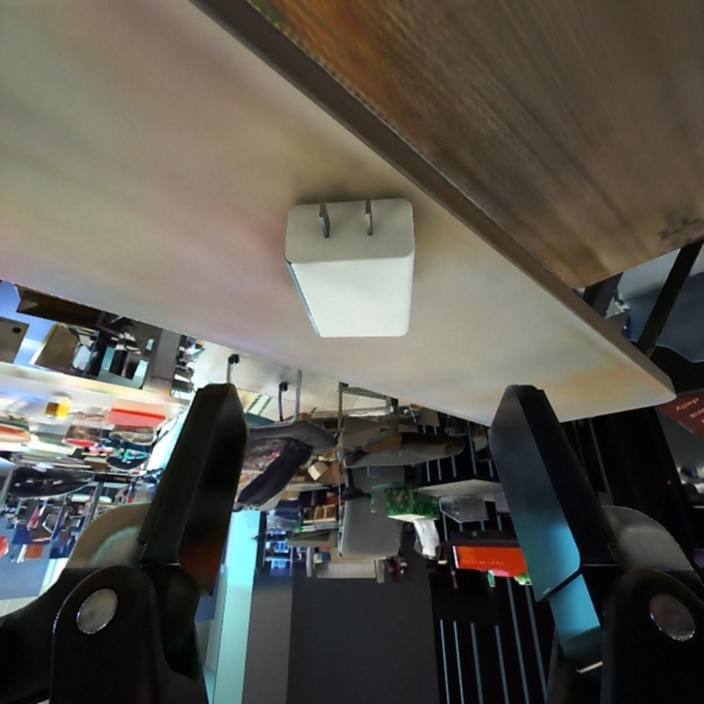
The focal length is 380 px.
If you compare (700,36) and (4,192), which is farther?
(700,36)

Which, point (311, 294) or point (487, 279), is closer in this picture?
point (311, 294)

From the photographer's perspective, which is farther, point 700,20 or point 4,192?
point 700,20

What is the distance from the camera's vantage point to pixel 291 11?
7.13 inches

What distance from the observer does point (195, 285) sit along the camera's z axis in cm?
16.3

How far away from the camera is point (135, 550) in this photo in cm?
6.2

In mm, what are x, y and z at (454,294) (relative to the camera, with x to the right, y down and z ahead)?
(45, -25, 167)

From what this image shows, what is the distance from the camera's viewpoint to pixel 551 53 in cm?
19.7

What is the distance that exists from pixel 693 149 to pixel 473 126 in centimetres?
14.7

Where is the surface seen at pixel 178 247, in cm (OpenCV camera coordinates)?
(-6.4, -3.8, 14.0)

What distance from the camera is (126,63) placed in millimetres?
85

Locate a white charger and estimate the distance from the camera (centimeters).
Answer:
[368,261], 10.9 centimeters

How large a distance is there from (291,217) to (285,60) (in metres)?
0.039

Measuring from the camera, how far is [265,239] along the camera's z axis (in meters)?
0.136

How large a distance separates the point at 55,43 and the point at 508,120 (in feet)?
0.745

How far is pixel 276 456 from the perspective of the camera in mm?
1888

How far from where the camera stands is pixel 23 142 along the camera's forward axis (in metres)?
0.103

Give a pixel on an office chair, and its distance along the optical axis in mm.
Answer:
[387,452], 1943 mm

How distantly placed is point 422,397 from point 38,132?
0.845 feet
